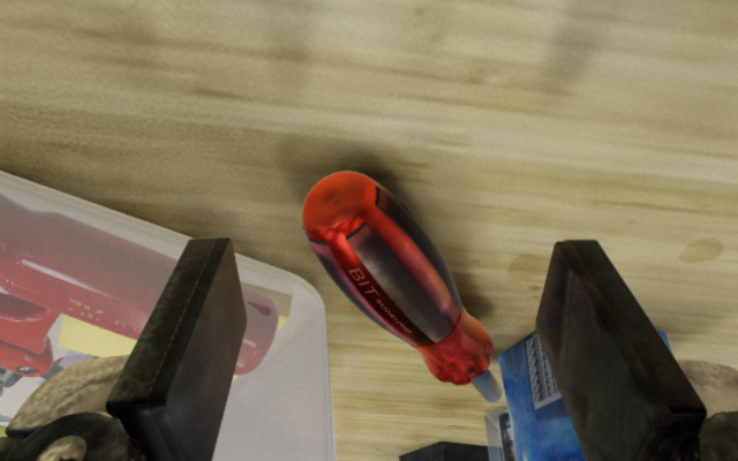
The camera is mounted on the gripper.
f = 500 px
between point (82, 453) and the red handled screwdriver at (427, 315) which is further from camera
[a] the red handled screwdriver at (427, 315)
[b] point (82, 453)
[a] the red handled screwdriver at (427, 315)
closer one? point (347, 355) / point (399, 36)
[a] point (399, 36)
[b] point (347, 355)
[a] point (399, 36)
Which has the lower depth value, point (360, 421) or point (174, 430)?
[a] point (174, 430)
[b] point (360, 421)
[a] point (174, 430)
